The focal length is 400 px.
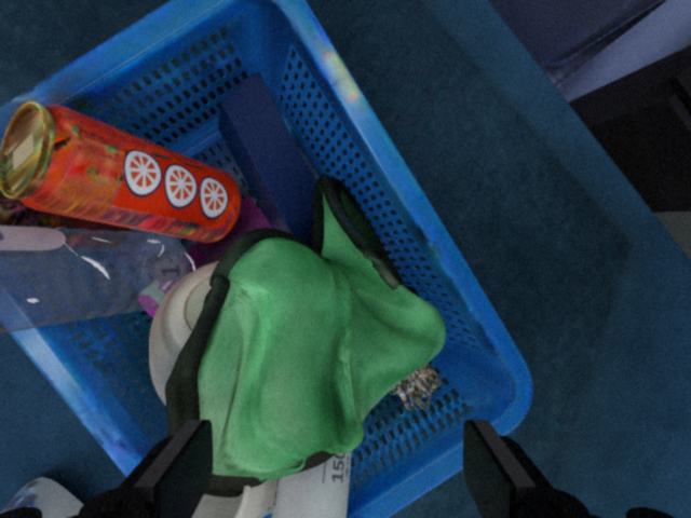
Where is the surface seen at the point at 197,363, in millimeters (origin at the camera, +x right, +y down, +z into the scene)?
(-79, 55, 210)

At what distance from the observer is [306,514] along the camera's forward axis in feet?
0.788

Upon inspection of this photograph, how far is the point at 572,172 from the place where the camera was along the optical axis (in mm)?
380

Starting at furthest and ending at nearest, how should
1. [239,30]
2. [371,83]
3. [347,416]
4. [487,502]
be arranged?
[371,83]
[239,30]
[347,416]
[487,502]

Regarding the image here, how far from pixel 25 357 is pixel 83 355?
14.1 cm

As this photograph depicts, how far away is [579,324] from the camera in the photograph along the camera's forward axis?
0.395m

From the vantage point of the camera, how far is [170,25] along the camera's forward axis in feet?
0.775

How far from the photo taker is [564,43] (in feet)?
1.597

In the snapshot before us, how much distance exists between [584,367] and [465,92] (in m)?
0.297

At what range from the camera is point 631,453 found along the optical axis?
1.358ft

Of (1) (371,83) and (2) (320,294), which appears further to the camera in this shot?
(1) (371,83)

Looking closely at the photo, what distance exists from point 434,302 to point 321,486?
0.154 metres

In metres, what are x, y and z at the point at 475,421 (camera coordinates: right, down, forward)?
(0.042, 0.053, 0.129)

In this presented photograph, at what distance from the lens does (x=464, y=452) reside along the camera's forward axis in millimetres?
133

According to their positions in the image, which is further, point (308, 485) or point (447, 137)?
point (447, 137)

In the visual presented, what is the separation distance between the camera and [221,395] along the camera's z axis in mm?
212

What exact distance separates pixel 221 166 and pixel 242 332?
0.191 meters
